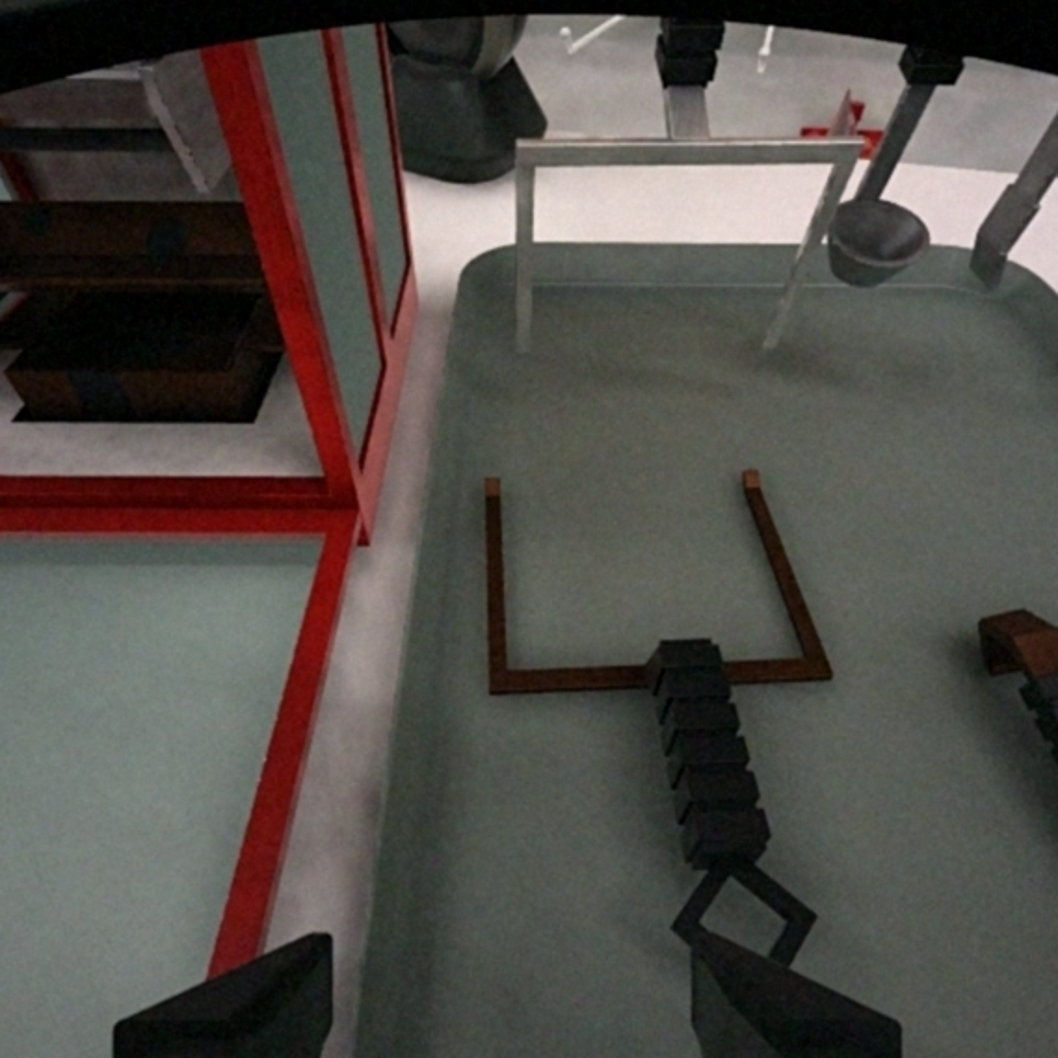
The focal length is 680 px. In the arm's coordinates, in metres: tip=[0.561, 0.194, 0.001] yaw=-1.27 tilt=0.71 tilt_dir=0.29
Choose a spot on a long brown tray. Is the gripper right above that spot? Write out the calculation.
Long brown tray: pixel (32, 248)
Where the gripper would land: (515, 1050)
Offset right in the picture ≈ -0.162 m
Offset up in the picture ≈ 0.214 m
Picture right, in the arm's axes = (cos(yaw), sin(yaw)) = (cos(-1.27), sin(-1.27)) = (0.296, -0.955)
Picture up, in the arm's axes = (-sin(yaw), cos(yaw)) = (0.955, 0.296)
Move = offset right · picture right + offset up · picture up = -0.162 · (0.296, -0.955) + 0.214 · (0.955, 0.296) = (0.156, 0.218) m
New position = tip + move = (0.561, 0.194) + (0.156, 0.218) = (0.717, 0.412) m
Length of the move = √(0.156² + 0.218²) = 0.268 m
Lined up (within 0.02 m)? 0.268 ≥ 0.02, so no
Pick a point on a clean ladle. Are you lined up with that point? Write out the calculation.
Clean ladle: pixel (865, 227)
Where the gripper would land: (515, 1050)
Offset right in the picture ≈ 0.121 m
Offset up in the picture ≈ 0.225 m
Picture right, in the arm's axes = (cos(yaw), sin(yaw)) = (cos(-1.27), sin(-1.27)) = (0.296, -0.955)
Picture up, in the arm's axes = (-sin(yaw), cos(yaw)) = (0.955, 0.296)
Move = offset right · picture right + offset up · picture up = 0.121 · (0.296, -0.955) + 0.225 · (0.955, 0.296) = (0.251, -0.049) m
New position = tip + move = (0.561, 0.194) + (0.251, -0.049) = (0.812, 0.145) m
Length of the move = √(0.251² + (-0.049)²) = 0.256 m
Lined up (within 0.02 m)? 0.256 ≥ 0.02, so no
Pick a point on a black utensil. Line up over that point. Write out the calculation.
Black utensil: pixel (711, 759)
Where the gripper would land: (515, 1050)
Offset right in the picture ≈ 0.040 m
Offset up in the picture ≈ 0.044 m
Picture right, in the arm's axes = (cos(yaw), sin(yaw)) = (cos(-1.27), sin(-1.27)) = (0.296, -0.955)
Picture up, in the arm's axes = (-sin(yaw), cos(yaw)) = (0.955, 0.296)
Move = offset right · picture right + offset up · picture up = 0.040 · (0.296, -0.955) + 0.044 · (0.955, 0.296) = (0.054, -0.025) m
New position = tip + move = (0.561, 0.194) + (0.054, -0.025) = (0.615, 0.169) m
Length of the move = √(0.054² + (-0.025)²) = 0.060 m
Lined up already (within 0.02 m)? 0.060 ≥ 0.02, so no
